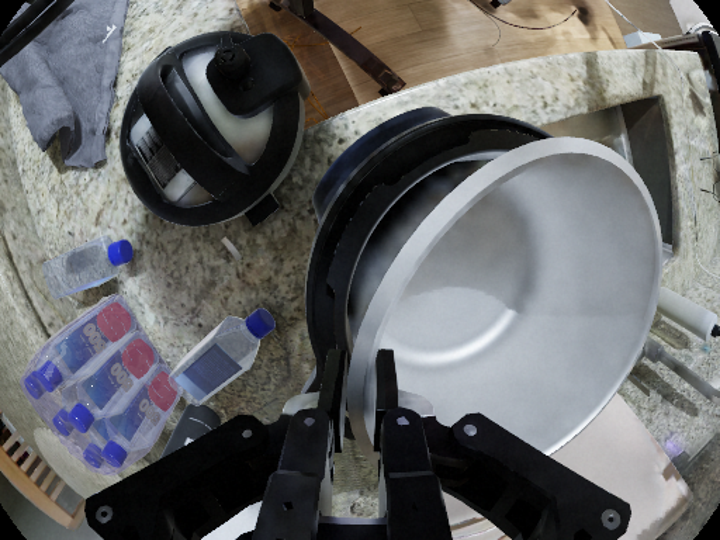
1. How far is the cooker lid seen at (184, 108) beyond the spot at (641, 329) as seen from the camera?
94 mm
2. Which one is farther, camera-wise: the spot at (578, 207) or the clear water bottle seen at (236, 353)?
the clear water bottle seen at (236, 353)
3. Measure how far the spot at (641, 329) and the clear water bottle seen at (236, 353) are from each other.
378 mm
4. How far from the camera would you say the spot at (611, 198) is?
114 mm
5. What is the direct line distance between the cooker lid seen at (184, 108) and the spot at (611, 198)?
339 mm
